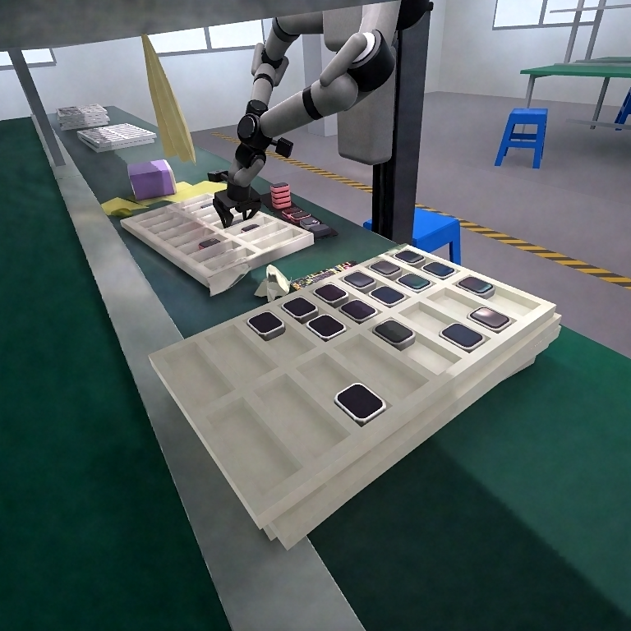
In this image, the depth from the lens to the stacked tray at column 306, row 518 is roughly 36 centimeters.
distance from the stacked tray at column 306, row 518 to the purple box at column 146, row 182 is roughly 129 centimeters
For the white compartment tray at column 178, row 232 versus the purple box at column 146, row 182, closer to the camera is the white compartment tray.
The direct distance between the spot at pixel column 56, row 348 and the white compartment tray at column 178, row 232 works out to 47 centimeters.
